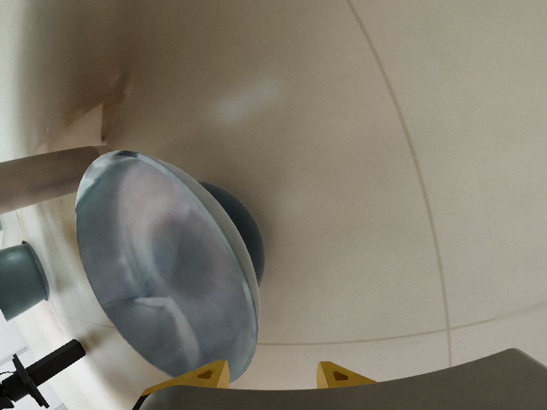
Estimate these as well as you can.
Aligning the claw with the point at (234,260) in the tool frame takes 1.6 centimeters to the left and 3.6 centimeters up.
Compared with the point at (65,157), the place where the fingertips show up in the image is lower.
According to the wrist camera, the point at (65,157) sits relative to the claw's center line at 5.4 centimeters up.
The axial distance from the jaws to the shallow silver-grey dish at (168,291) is 9.2 centimeters.
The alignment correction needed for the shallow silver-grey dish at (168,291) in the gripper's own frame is 8.3 centimeters to the left and 4.6 centimeters down.
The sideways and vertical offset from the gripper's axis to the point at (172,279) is 7.7 centimeters to the left and 3.3 centimeters down.
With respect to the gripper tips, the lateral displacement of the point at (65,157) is 19.6 centimeters to the left.
